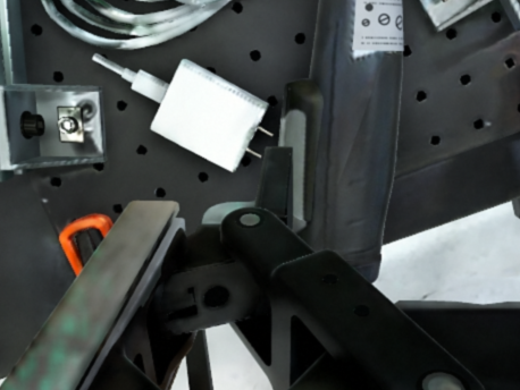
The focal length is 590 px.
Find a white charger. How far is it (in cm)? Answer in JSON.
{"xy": [224, 141], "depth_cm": 29.7}
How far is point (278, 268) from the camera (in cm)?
9.9
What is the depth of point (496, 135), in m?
0.324
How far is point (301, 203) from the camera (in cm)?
29.0
